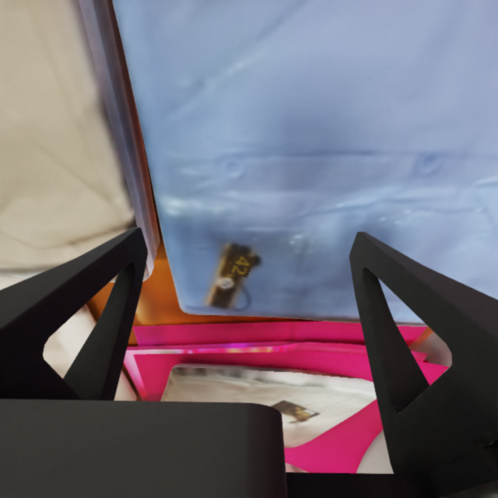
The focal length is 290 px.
How much does the wrist need to advance for the fingertips to be even with the pink mailer bag located at [310, 347]? Round it. Say it as you would aloud.
Answer: eight centimetres
Left or right: which way must the jaws travel to line up with the pink mailer bag located at [310, 347]?
Answer: right
Relative to my gripper, is point [479, 99] on the left or the right?
Answer: right
Sighting down the gripper, is point [50, 8] within 5 centimetres of that line? Answer yes or no.
Answer: no
Does the end effector need a leftward or rightward shift to align with point [175, 112]?
Answer: left
In the approach direction, what's the distance between the fingertips and point [479, 99]? Round it. Say it as you would aloud.
Answer: four centimetres
